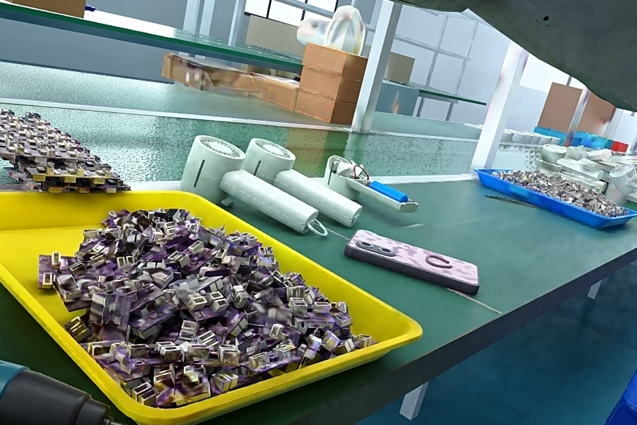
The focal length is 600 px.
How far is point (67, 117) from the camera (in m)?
0.992
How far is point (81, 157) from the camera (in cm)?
56.6
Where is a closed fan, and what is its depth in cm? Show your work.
Position in the image: (210, 166)
Opposite edges: (187, 159), (318, 212)
Size in the image = √((318 - 187)² + (212 - 159)²) = 141 px
True size ≈ 16.9 cm
Distance = focal length × true size / size in the image = 600 × 16.9 / 141 = 71.9 cm
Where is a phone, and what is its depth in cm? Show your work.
Position in the image: (396, 259)
Opposite edges: (348, 241), (479, 282)
Size in the image = √((479 - 348)² + (282 - 241)²) = 137 px
True size ≈ 15.5 cm
Distance = focal length × true size / size in the image = 600 × 15.5 / 137 = 67.9 cm
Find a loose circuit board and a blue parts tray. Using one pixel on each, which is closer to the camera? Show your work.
Loose circuit board: at (142, 352), depth ≈ 34.1 cm
Blue parts tray: at (547, 187), depth ≈ 136.1 cm
Compare the depths: 34.1 < 136.1
Closer: loose circuit board
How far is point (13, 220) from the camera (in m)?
0.521
